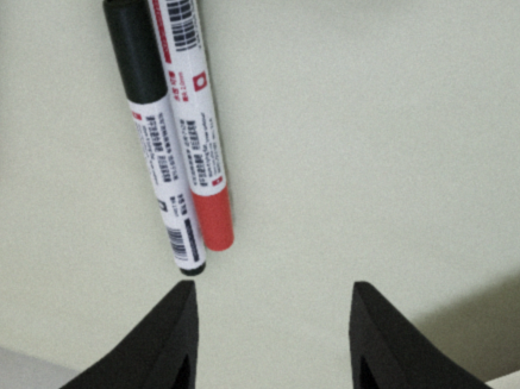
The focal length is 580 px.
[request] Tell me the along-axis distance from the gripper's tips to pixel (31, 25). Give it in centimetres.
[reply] Looks like 12.5 cm.
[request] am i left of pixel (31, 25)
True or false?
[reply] false
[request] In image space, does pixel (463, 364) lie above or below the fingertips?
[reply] In the picture, pixel (463, 364) is below the fingertips.
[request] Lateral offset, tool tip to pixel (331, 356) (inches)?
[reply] It comes to 1.5 in to the right.
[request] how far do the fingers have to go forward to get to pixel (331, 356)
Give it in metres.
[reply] 0.158 m along the approach axis.
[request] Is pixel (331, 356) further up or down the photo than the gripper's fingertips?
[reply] In the photo, pixel (331, 356) appears further down.
